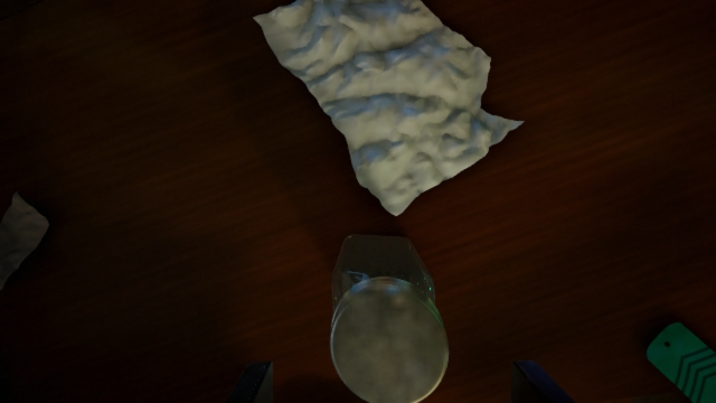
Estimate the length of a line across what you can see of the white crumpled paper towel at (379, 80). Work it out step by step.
Actual size: about 9.3 cm
Endpoints: (328, 114), (454, 31)
Size in pixels = sqrt((454 - 328)^2 + (114 - 31)^2) = 151 px
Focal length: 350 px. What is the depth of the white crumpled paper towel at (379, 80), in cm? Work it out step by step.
Depth = focal length * actual size / size in pixels = 350 * 9.3 / 151 = 21.6 cm
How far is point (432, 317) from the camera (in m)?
0.13
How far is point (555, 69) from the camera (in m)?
0.23
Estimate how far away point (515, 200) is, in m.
0.23
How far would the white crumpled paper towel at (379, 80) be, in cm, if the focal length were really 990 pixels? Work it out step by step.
Depth = focal length * actual size / size in pixels = 990 * 9.3 / 151 = 61.0 cm
